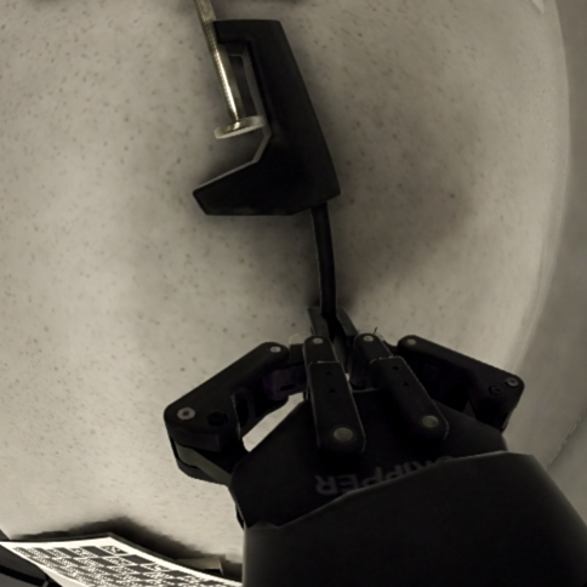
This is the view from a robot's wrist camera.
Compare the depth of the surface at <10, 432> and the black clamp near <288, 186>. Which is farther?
surface at <10, 432>
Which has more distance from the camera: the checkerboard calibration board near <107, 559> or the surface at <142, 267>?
checkerboard calibration board near <107, 559>
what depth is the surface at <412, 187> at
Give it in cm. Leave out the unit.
16.5
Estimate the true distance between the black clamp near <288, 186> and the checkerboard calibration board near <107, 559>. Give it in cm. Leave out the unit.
39.8
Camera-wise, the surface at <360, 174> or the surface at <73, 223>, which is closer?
surface at <73, 223>
